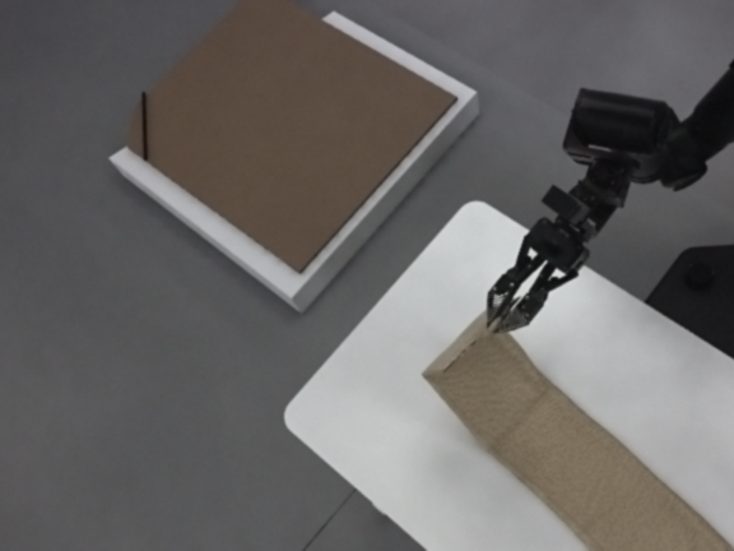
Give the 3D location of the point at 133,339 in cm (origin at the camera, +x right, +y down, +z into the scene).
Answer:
(-73.6, 20.3, 250.4)

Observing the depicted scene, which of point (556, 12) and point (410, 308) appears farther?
point (556, 12)

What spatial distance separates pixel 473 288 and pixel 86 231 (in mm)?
1684

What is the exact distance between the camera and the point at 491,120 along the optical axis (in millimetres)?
2603

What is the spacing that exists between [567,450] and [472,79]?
65.27 inches

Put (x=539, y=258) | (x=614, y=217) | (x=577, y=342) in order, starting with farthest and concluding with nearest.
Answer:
(x=614, y=217) > (x=577, y=342) > (x=539, y=258)

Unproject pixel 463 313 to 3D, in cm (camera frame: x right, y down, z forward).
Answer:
(18.4, 7.2, 149.4)

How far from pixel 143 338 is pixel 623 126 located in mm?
1834

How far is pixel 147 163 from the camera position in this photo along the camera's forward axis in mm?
2638

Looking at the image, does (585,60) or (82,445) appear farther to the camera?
(585,60)

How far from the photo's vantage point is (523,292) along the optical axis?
1489mm

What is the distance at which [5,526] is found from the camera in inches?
91.41

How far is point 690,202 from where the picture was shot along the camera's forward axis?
2.347 metres

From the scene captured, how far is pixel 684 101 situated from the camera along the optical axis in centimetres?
249.7

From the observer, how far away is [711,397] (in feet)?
4.406

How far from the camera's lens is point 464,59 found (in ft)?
8.957

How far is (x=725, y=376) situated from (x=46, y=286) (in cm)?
213.7

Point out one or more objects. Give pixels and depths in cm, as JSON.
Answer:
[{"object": "brown board", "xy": [247, 98], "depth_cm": 265.2}, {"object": "beige towel", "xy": [589, 490], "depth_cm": 131.2}, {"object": "white box", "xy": [210, 228], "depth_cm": 248.0}]
